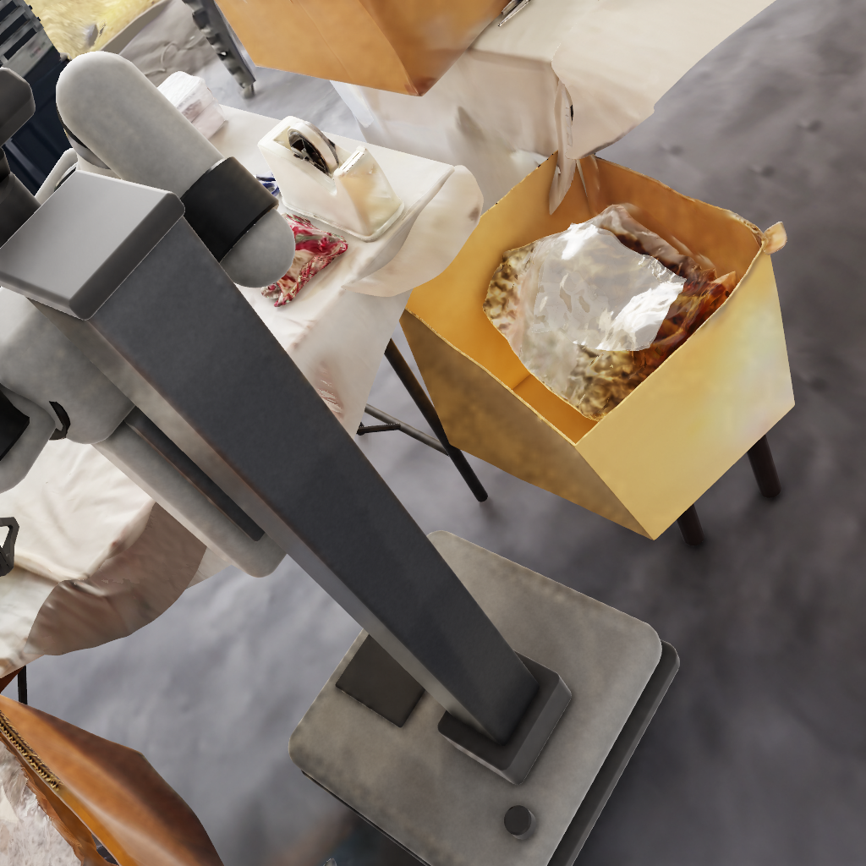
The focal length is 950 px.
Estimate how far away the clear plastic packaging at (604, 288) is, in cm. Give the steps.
Actual size ≈ 15.9 cm
Edges: (574, 343), (628, 248)
Size in the image = sqrt((628 - 574)^2 + (343 - 248)^2) = 109 px
Depth = focal length * actual size / size in the image = 950 * 15.9 / 109 = 138.6 cm
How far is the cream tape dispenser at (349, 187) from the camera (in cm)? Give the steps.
Actual size ≈ 22.4 cm
Edges: (258, 147), (402, 210)
Size in the image = sqrt((402 - 258)^2 + (210 - 147)^2) = 157 px
Depth = focal length * actual size / size in the image = 950 * 22.4 / 157 = 135.5 cm
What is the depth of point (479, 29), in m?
1.460
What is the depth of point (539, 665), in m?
1.382
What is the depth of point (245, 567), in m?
1.036
